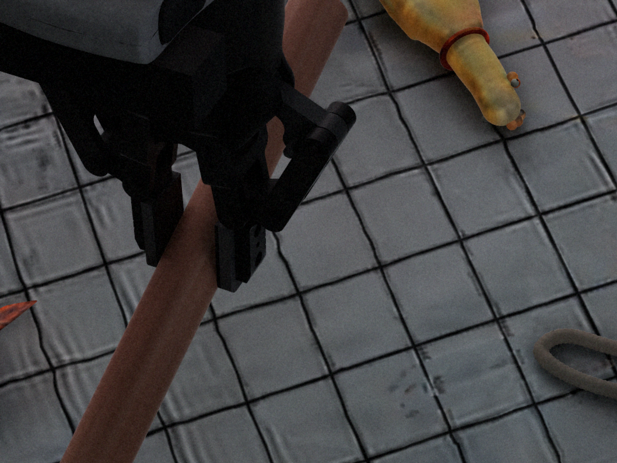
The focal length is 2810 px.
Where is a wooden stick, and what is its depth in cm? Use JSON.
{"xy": [146, 333], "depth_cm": 112.0}
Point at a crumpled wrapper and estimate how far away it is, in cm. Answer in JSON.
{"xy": [6, 316], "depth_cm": 123.8}
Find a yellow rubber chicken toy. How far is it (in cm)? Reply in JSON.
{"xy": [463, 34], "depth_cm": 130.5}
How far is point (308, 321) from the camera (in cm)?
124.6
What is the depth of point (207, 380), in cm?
123.0
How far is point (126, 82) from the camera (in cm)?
98.7
